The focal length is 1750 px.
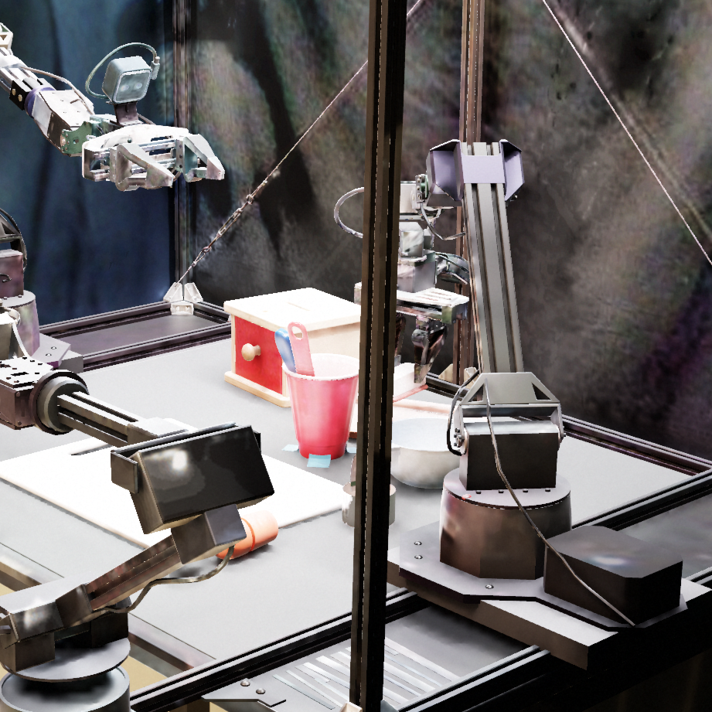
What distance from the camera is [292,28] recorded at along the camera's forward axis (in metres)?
2.471

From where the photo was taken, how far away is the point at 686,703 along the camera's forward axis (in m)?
2.192

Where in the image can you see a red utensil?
[302,367]

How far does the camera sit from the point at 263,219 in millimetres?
2596

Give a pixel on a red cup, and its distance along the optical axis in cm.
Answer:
(323, 397), 205.5 cm

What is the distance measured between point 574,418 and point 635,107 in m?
0.403

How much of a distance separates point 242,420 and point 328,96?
502 mm

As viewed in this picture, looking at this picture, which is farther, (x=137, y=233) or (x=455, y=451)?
(x=137, y=233)

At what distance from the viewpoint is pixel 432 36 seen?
89.62 inches

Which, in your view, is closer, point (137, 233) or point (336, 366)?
point (336, 366)

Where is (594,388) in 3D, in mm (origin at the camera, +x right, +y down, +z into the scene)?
(298, 40, 2185)

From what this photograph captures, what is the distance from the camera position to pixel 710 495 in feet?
6.593

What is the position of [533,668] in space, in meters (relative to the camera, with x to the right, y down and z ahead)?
(0.159, 0.279, 1.567)

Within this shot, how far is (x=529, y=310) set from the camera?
2241mm

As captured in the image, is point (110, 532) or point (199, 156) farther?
point (199, 156)

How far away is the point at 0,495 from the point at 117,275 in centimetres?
76.0

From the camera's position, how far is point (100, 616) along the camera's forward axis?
1353 mm

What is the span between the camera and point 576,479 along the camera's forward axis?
2.047 m

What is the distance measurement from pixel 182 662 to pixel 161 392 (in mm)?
799
